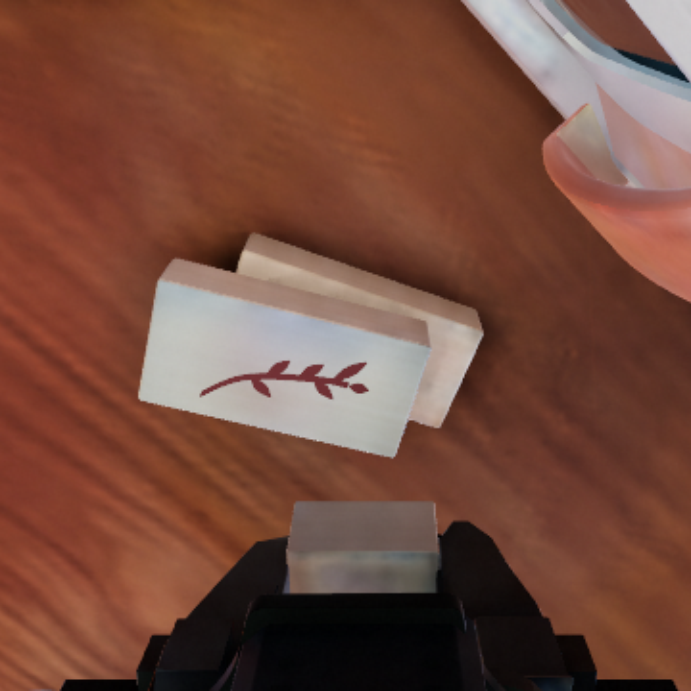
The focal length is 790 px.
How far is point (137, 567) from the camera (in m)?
0.24
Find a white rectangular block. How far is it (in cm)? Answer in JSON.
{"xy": [277, 356], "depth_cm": 17.7}
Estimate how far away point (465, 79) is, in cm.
18.0
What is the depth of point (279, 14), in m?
0.17
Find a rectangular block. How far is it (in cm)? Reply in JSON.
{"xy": [453, 329], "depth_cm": 19.1}
